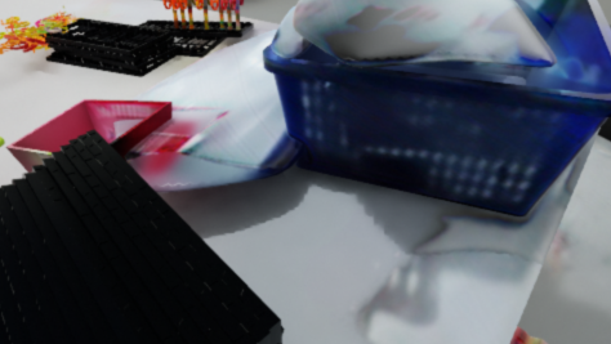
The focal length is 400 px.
Between the blue plastic basket located at [514, 93] and the spot at pixel [32, 321], how far is it? Tell me briefly.
0.317 m
What's nearer the camera in this picture, the blue plastic basket located at [514, 93] or the spot at pixel [148, 277]? Tell me briefly.
The spot at pixel [148, 277].
Estimate depth: the spot at pixel [563, 186]. Tell me briefly.
Roughly 0.408 m from the viewpoint.
